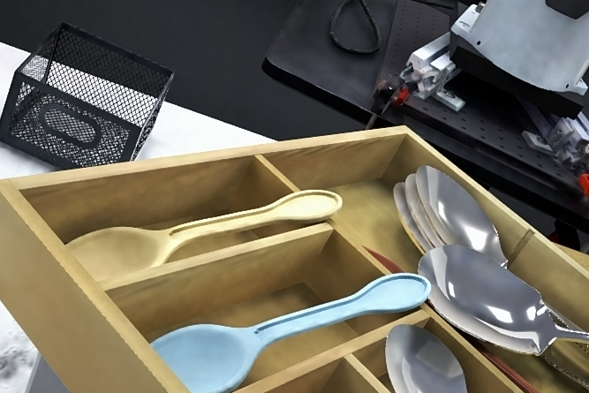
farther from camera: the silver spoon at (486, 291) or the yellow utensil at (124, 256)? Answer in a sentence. The silver spoon is farther.
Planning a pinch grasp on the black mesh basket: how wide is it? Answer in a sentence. I'd say 4.6 inches.
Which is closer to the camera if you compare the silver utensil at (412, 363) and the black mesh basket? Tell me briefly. Going with the silver utensil.
